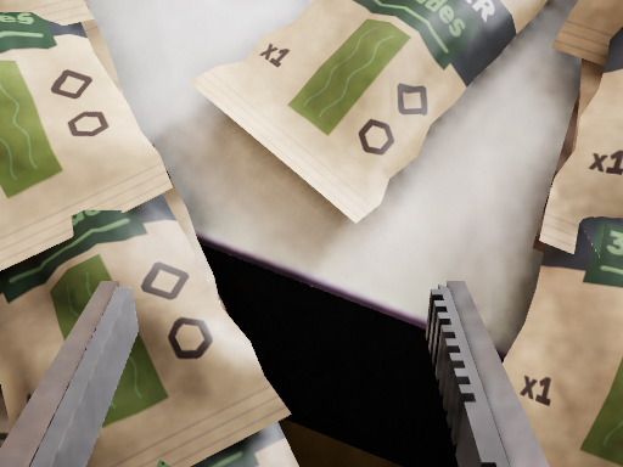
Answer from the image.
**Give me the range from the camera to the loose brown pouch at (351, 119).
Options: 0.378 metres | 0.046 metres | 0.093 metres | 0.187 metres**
0.187 metres

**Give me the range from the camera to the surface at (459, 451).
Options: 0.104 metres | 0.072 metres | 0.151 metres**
0.104 metres

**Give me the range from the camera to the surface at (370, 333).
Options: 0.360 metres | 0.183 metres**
0.183 metres

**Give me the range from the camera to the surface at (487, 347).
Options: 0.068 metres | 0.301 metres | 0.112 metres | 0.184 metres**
0.112 metres

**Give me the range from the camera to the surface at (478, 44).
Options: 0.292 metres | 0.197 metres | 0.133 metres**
0.197 metres

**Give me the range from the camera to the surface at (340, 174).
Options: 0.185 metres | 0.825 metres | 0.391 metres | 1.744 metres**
0.185 metres

